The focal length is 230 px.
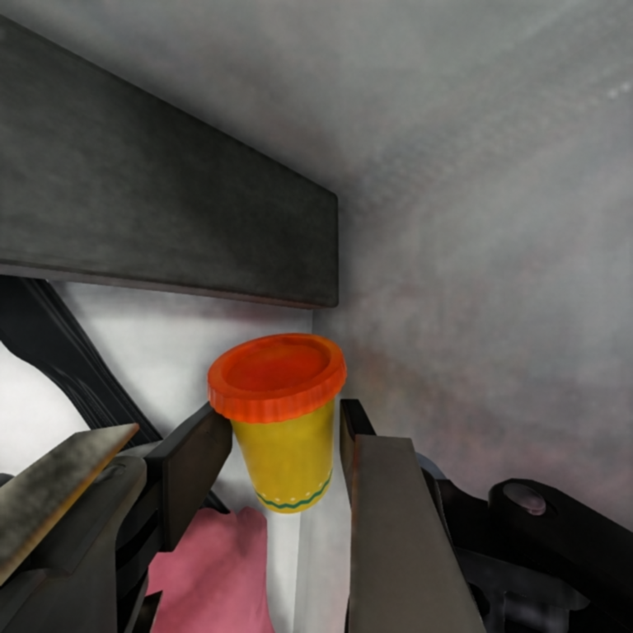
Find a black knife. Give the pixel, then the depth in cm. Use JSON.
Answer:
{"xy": [90, 418], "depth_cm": 7.6}

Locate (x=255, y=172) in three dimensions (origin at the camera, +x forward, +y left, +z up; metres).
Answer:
(0.080, 0.021, 0.049)

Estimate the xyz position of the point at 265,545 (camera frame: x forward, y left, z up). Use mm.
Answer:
(106, 23, -104)

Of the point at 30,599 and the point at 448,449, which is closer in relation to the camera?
the point at 30,599

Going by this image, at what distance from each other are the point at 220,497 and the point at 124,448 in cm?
4.8

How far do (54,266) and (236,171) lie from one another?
0.178 feet

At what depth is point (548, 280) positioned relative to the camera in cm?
5.3

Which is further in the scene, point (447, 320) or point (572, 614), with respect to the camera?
point (447, 320)

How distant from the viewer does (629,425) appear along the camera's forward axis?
0.04 m

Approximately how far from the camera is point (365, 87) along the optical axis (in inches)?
2.40

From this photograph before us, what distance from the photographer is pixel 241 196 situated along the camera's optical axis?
77 mm

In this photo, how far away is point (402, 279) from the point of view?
3.30 inches

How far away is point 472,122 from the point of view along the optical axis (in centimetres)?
6.3

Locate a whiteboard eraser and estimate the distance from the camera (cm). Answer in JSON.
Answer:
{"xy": [166, 176], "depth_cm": 6.4}

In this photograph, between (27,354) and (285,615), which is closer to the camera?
(27,354)

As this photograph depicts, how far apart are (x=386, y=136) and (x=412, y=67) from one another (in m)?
0.02

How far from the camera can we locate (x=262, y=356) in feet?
0.32

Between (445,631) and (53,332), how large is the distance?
0.345 ft

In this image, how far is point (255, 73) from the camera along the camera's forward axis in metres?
0.06
